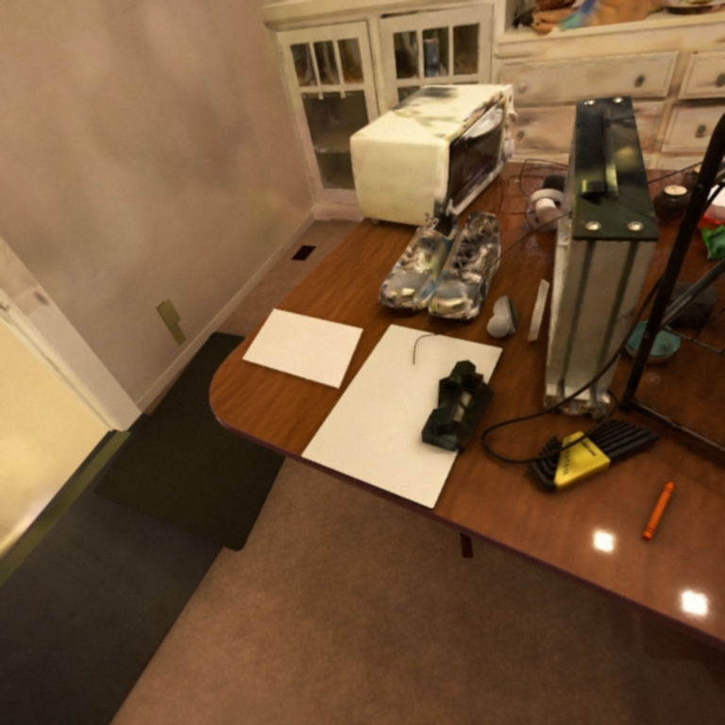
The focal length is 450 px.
[request] Which is the more faraway one, the white toaster oven at pixel <415, 142> or the black cable at pixel <616, 402>?
[reply] The white toaster oven.
[request] Seen from the camera, which is farther off, the spot at pixel <717, 723> or the black clamp at pixel <459, 417>?
[reply] The spot at pixel <717, 723>.
[request] I need to know: is the spot at pixel <658, 30> nearer the camera than the white paper sheet at pixel <278, 337> is? (yes/no)
[reply] No.
[request] What's the camera depth reading for the dark wire rack at pixel <712, 177>? No need to be exact. Spell it out.
[reply] Forty centimetres.
[request] How far apart are the spot at pixel <244, 362> and the dark wire rack at pixel <712, 177> in real space, point to point? No need to be exact. Spell it out.
[reply] Seventy centimetres.
